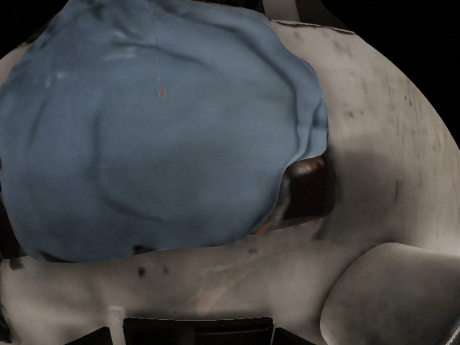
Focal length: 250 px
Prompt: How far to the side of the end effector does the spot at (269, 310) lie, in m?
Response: 0.039 meters to the right

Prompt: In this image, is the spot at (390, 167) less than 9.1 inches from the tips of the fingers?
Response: yep

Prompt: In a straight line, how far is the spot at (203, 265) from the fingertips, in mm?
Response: 42 millimeters

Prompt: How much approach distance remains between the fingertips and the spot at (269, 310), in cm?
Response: 0.8 centimeters

